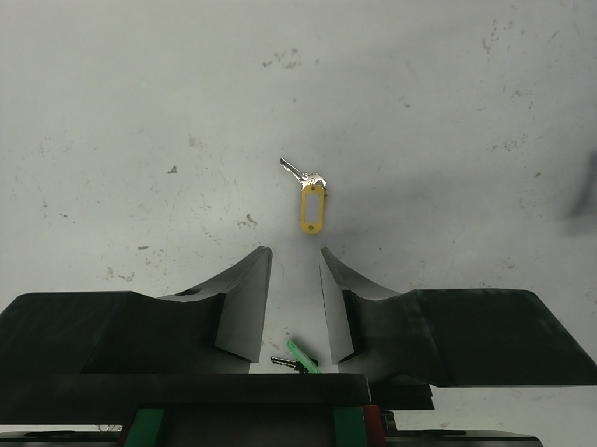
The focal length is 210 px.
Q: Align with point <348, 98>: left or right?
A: right
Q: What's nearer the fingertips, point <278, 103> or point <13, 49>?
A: point <278, 103>
